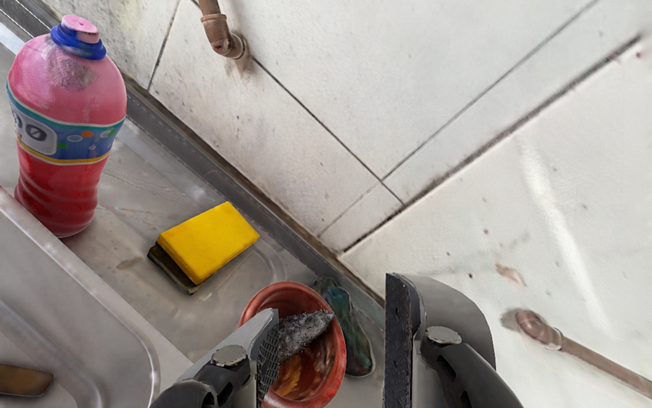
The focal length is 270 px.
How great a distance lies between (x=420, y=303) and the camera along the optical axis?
74mm

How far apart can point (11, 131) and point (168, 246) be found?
9.18 inches

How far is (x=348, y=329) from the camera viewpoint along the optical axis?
0.41 meters

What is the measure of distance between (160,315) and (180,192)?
186mm

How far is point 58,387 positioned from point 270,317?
26.6 centimetres

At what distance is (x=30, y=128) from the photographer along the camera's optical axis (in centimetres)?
18.9

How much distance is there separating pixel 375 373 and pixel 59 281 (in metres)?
0.42

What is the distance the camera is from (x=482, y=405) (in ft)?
0.14

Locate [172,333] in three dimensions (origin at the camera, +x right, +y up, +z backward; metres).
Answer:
(-0.171, -0.144, -0.298)

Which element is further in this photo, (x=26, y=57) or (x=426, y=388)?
(x=26, y=57)

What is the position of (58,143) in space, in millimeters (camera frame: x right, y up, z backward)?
(-199, 45, -198)

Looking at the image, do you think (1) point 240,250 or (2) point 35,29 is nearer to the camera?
(1) point 240,250

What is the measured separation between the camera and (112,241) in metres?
0.32

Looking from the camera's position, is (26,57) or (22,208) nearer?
(26,57)

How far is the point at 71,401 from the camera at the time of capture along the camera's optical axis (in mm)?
224

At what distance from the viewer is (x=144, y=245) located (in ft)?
1.10

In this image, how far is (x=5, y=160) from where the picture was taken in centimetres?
29.7
